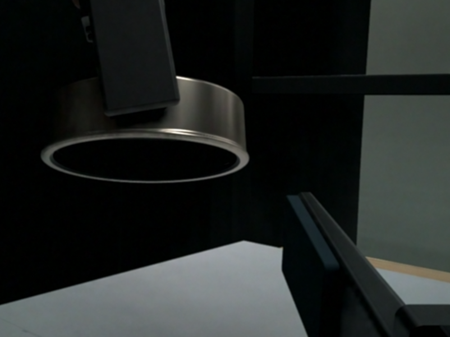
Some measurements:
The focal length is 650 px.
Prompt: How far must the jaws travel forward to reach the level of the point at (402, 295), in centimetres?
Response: Still 28.7 centimetres.

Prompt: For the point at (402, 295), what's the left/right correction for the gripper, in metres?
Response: Roughly 0.190 metres to the right for the point at (402, 295).

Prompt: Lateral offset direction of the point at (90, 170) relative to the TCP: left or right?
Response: Left for the point at (90, 170).

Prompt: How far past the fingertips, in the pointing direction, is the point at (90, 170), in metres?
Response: It's 0.085 metres.

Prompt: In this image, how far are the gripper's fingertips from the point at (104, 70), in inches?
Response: I'd put it at 2.0 inches.

